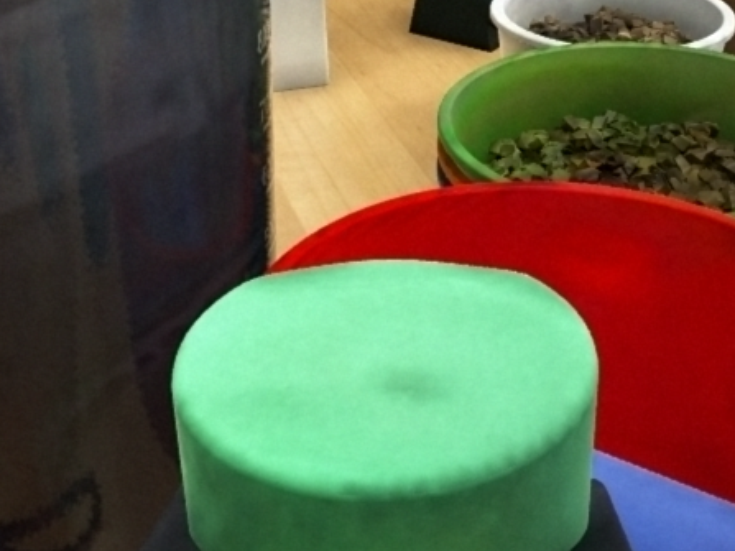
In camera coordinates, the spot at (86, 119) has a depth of 258 mm.
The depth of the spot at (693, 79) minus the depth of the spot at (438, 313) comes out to 312 mm.
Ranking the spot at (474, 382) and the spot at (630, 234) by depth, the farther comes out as the spot at (630, 234).
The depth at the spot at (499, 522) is 118 mm.
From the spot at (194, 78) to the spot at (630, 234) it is 118 mm.
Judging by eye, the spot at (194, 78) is 267 mm from the camera.
